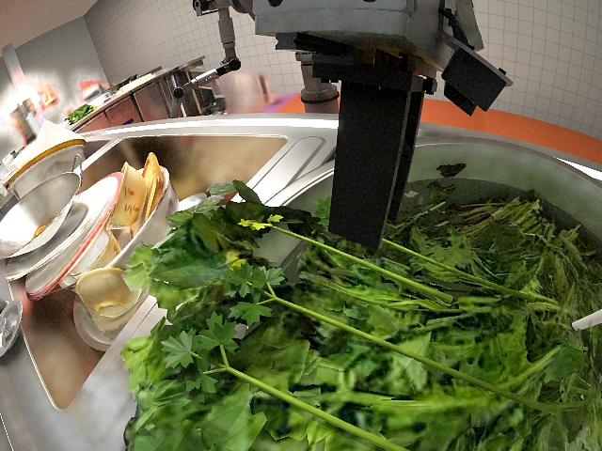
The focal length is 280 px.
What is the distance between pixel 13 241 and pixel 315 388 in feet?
2.087

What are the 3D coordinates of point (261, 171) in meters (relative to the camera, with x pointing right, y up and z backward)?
(-0.045, 0.062, -0.311)

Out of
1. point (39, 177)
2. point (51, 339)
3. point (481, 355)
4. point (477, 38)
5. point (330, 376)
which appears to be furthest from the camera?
point (39, 177)

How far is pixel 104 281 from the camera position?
30.4 centimetres

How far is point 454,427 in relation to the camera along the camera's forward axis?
0.281 ft

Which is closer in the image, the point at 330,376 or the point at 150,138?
the point at 330,376

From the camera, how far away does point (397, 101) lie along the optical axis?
9.7cm

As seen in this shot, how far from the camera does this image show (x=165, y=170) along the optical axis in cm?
44.5

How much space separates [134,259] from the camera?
0.137 metres

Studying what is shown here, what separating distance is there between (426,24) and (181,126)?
544 millimetres

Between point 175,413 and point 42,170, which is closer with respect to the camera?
point 175,413

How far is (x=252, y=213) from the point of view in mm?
186

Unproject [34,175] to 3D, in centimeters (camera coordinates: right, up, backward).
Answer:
(-71.5, 13.5, -49.0)

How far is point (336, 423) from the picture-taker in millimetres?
86

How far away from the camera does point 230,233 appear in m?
0.173

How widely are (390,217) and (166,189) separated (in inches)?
13.99

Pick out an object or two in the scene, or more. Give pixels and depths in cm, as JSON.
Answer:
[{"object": "herb sprig", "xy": [243, 292], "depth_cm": 13.5}, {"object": "leafy sprig", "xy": [370, 266], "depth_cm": 16.8}, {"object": "green herb stem", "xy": [497, 286], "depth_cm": 16.5}, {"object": "cream bowl", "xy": [102, 295], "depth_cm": 30.1}]

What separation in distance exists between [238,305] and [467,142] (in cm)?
27.6
